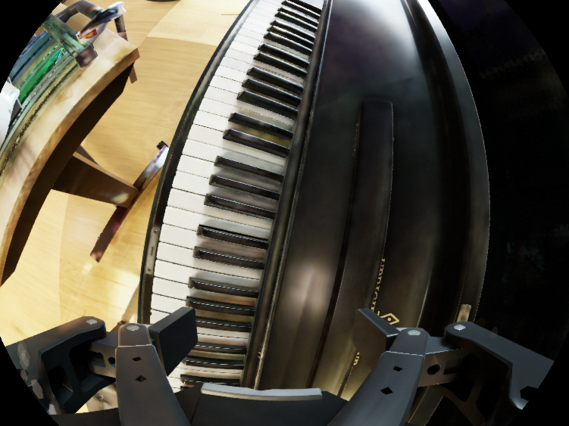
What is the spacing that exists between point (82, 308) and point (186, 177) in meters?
1.190

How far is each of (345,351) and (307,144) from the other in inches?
8.85

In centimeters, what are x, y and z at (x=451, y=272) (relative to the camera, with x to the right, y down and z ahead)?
(13.5, 4.8, 12.9)

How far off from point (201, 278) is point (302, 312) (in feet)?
0.457

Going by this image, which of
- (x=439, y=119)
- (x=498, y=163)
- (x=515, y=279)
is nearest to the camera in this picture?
(x=515, y=279)

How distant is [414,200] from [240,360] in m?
0.318

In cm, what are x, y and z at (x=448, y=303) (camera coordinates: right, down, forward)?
(12.9, 7.1, 12.0)

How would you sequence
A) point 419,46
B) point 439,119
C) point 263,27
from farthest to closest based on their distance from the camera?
1. point 263,27
2. point 419,46
3. point 439,119

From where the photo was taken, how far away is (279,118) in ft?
1.009

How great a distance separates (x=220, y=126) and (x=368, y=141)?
0.651 ft

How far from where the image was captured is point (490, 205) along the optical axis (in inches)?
5.53

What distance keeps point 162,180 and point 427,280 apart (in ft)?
1.107

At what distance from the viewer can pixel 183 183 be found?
0.830ft

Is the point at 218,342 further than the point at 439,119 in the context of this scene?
Yes

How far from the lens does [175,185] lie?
0.816ft

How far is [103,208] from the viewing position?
0.787 meters

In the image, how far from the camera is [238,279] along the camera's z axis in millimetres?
273

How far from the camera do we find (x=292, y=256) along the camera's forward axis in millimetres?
218

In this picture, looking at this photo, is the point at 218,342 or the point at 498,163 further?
the point at 218,342

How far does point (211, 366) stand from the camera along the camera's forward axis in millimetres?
237

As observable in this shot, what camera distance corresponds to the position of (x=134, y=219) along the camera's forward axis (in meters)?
0.845

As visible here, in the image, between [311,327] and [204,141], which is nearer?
[311,327]

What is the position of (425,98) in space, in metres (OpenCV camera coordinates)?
(0.166, -0.135, 0.187)
